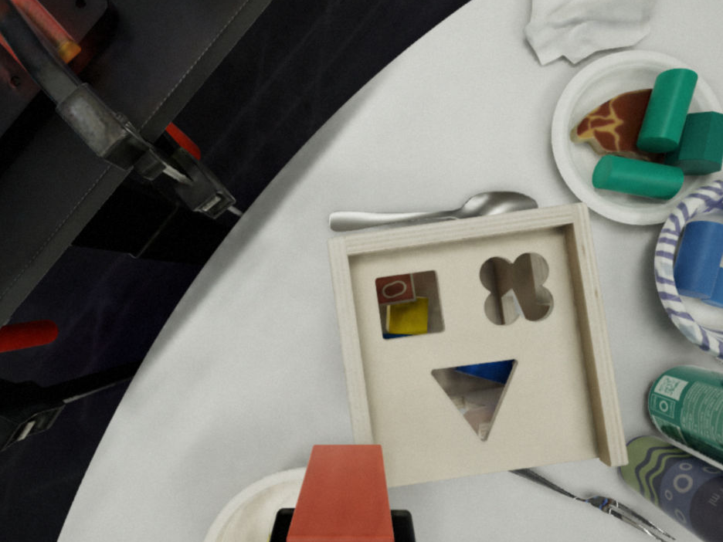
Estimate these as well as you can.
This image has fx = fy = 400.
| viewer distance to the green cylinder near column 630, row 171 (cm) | 32.5 |
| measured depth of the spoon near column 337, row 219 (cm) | 34.7 |
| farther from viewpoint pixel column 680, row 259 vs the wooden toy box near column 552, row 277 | pixel column 680, row 259 |
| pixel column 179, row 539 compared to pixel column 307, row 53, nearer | pixel column 179, row 539 |
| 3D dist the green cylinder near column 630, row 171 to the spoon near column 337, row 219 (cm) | 24.5 |
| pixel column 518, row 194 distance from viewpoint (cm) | 33.8 |
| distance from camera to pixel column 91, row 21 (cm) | 19.6 |
